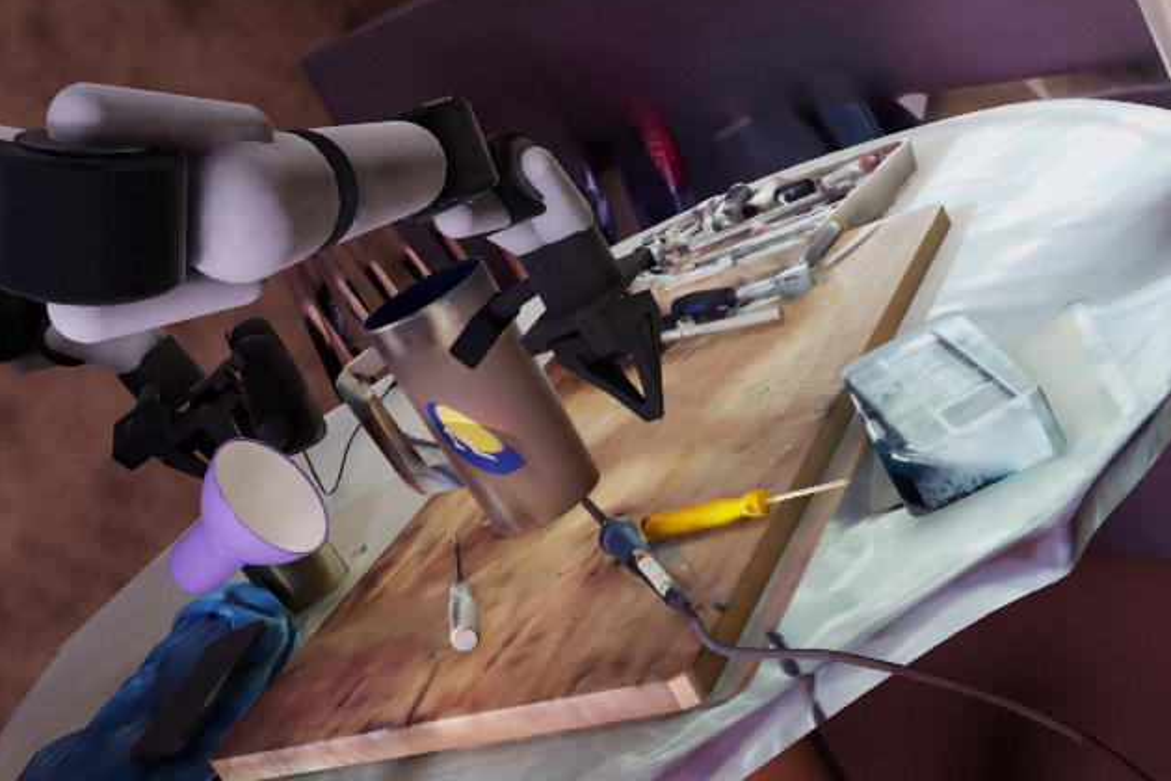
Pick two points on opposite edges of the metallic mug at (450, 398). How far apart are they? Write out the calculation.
True size: about 22.5 cm
Edges: (394, 295), (525, 533)
Apparent size = sqrt((525 - 394)^2 + (533 - 295)^2) = 272 px
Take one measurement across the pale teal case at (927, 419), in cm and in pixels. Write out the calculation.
True size: about 10.5 cm
Edges: (875, 446), (1023, 372)
Apparent size = sqrt((1023 - 875)^2 + (446 - 372)^2) = 165 px
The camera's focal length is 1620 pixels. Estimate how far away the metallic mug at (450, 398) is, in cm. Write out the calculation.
Depth = focal length * true size / apparent size = 1620 * 22.5 / 272 = 134.0 cm
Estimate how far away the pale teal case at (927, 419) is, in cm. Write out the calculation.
Depth = focal length * true size / apparent size = 1620 * 10.5 / 165 = 103.1 cm
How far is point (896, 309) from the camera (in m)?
1.357
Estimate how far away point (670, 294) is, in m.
1.604
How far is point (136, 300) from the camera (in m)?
0.721
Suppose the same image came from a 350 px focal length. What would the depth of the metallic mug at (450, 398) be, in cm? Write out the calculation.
Depth = focal length * true size / apparent size = 350 * 22.5 / 272 = 29.0 cm
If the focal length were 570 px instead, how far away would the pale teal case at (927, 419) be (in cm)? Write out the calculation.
Depth = focal length * true size / apparent size = 570 * 10.5 / 165 = 36.3 cm
